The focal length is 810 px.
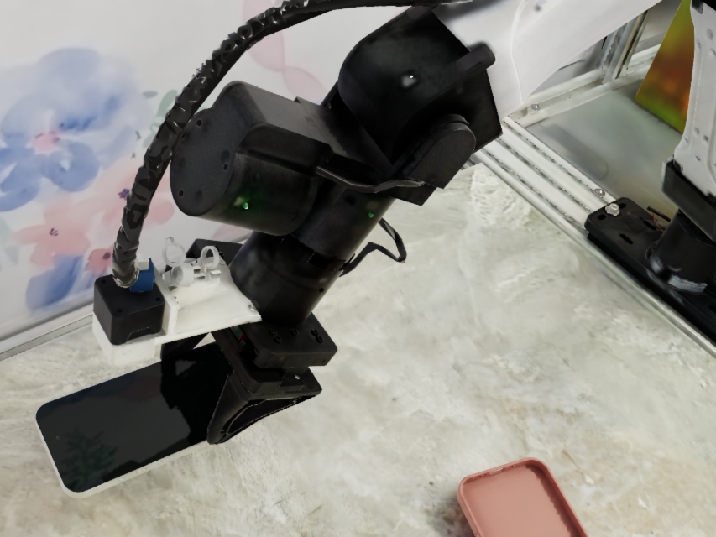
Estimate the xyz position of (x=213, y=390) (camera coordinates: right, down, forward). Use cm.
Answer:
(-10.0, 8.5, 56.0)

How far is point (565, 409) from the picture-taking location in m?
0.685

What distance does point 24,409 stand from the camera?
0.603 m

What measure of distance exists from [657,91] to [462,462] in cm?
60.0

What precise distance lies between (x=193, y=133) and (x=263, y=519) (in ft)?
0.957

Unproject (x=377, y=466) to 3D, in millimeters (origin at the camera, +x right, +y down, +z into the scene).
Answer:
(15, 151, 619)

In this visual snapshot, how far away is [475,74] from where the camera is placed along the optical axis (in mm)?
416

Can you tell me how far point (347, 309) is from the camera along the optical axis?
28.42 inches

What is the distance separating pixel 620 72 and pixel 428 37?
72.4 cm

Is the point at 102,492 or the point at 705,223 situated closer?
the point at 102,492

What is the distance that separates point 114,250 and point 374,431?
1.069 feet

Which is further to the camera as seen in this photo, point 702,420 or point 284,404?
point 702,420

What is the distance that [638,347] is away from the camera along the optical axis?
74.7 centimetres

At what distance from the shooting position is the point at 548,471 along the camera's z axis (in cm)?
60.5

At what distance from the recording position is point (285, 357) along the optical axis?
48.2 cm

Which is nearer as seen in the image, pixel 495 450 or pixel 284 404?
pixel 284 404

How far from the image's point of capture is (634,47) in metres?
1.052
